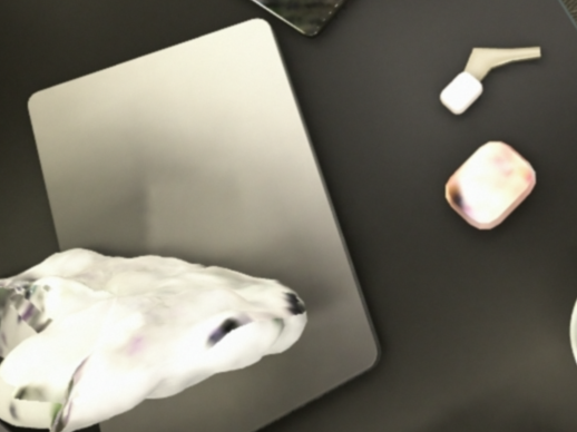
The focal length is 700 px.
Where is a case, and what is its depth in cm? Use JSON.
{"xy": [497, 194], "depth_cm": 48.7}
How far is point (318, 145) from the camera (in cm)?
54.5
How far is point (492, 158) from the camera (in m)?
0.492
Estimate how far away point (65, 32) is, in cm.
60.6
